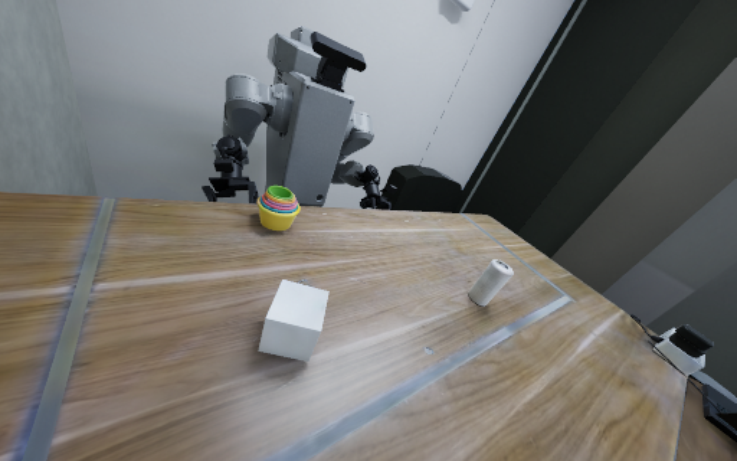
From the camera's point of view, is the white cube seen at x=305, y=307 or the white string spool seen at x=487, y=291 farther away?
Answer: The white string spool.
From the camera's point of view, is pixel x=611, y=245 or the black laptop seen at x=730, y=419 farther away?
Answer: Pixel x=611, y=245.
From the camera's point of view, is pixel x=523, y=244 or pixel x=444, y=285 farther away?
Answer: Pixel x=523, y=244.
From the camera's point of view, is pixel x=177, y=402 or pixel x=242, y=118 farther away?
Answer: Pixel x=242, y=118.
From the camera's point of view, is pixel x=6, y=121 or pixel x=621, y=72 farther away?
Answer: Pixel x=621, y=72.
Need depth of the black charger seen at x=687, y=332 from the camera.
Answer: Around 61.5 centimeters.
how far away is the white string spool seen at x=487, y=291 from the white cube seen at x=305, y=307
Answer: Around 40.7 centimeters.
